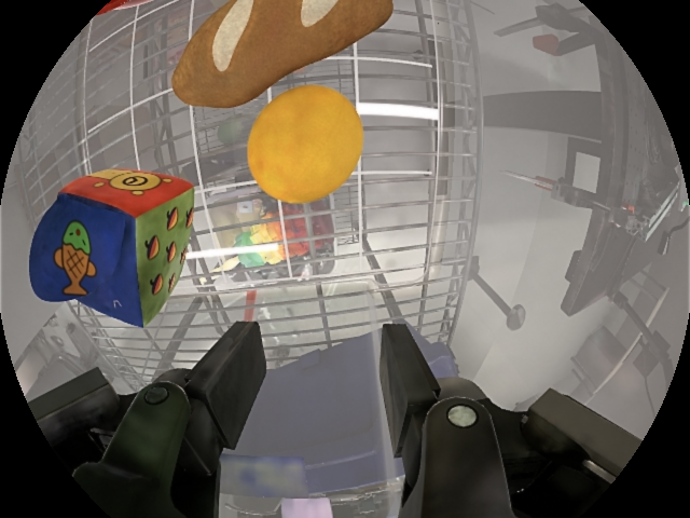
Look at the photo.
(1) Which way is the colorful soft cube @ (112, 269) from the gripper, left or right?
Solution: My answer: left.
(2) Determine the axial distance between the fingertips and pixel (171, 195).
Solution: Approx. 5.3cm.
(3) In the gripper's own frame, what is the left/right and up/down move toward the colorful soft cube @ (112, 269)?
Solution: The gripper should go 11.6cm left and 2.3cm up.
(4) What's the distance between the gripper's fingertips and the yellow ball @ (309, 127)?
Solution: Something like 8.7cm.
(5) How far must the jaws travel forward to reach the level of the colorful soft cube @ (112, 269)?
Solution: 1.3cm along the approach axis.
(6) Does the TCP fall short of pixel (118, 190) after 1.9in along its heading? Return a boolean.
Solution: false
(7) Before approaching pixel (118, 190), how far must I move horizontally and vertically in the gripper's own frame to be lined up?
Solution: Move 11.8cm left and 6.5cm up.
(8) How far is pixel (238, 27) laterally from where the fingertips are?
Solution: From here, 4.2cm left.
